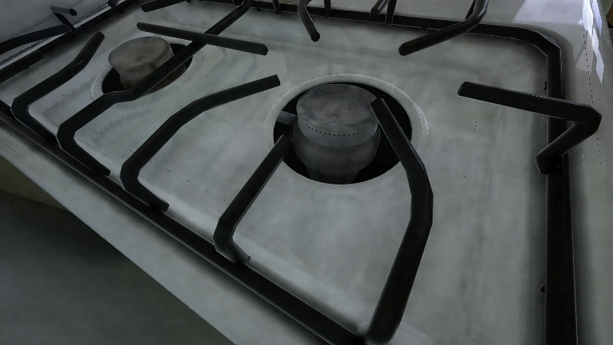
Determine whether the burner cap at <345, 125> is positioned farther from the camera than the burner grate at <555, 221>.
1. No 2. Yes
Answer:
2
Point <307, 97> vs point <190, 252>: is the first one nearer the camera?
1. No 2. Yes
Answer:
1
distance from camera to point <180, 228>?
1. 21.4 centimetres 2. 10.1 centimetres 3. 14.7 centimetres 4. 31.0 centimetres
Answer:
2
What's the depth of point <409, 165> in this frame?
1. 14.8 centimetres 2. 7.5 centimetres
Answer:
2
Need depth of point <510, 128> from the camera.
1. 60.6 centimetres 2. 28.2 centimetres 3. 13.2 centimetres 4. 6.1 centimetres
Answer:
3
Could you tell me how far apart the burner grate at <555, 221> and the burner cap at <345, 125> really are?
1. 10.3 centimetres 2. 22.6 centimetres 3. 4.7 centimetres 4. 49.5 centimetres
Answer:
1
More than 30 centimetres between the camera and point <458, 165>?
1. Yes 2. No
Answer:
2
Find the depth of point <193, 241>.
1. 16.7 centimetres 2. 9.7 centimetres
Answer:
2
